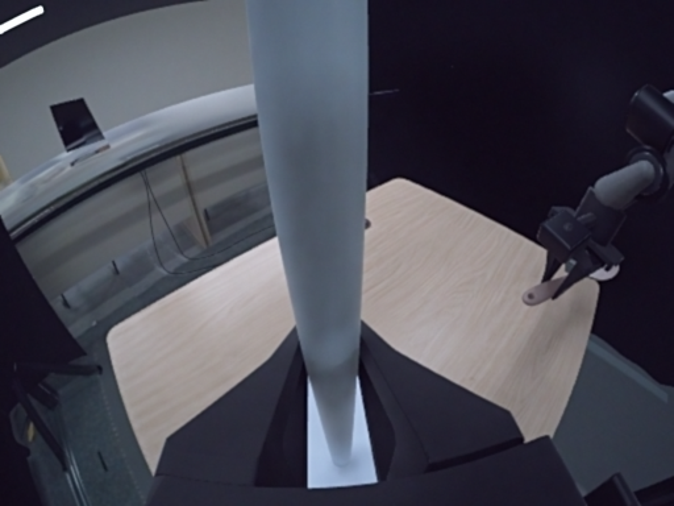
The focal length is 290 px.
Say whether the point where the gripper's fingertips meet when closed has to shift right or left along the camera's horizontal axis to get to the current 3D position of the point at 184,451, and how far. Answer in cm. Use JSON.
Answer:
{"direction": "left", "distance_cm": 2.2}

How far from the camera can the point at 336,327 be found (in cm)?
7.3

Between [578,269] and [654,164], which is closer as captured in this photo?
[654,164]

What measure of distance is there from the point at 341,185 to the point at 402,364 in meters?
0.047

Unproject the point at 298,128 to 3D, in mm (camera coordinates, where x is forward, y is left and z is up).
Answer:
(41, 6, 19)

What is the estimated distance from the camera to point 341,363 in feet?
0.282

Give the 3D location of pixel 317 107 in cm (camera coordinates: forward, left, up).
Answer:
(3.9, 0.3, 2.1)

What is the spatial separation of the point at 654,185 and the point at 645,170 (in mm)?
21

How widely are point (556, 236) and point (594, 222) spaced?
7.7cm

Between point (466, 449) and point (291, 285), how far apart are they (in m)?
0.050

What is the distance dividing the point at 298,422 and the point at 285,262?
0.059 metres

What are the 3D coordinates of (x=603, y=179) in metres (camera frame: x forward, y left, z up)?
(0.212, -0.282, 0.077)

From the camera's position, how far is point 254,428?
0.146ft

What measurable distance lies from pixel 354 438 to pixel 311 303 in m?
0.265

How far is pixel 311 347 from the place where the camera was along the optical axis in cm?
8.1

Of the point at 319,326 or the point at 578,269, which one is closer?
the point at 319,326

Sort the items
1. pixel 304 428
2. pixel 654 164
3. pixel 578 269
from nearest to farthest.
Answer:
1. pixel 304 428
2. pixel 654 164
3. pixel 578 269

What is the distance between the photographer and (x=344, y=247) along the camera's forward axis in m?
0.057

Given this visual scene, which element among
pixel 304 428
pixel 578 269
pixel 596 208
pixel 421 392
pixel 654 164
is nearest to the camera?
pixel 421 392

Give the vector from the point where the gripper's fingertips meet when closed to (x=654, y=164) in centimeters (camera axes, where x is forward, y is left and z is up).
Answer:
(3.5, -30.6, 11.7)

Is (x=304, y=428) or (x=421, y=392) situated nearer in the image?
(x=421, y=392)

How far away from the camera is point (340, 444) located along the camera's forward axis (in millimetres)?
161

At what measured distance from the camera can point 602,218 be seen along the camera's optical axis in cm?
21.9

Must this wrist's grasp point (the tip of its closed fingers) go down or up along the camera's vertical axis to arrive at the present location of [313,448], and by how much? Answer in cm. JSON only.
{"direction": "down", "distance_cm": 16.7}

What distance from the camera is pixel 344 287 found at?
6.5 centimetres

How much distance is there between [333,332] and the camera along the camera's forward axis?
74 millimetres

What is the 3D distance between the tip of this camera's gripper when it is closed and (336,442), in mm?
95
